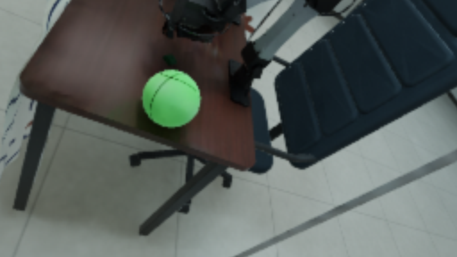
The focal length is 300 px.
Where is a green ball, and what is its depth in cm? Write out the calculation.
Location: (177, 106)
Endpoints: (142, 98), (199, 98)
Size in the image = 199 − 142 = 57 px
Physical size ≈ 12.6 cm
Distance = focal length × physical size ÷ size in the image = 300 × 12.6 ÷ 57 = 66.3 cm
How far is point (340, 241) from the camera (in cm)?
197.2
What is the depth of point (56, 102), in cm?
63.6
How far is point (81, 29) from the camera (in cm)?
78.2
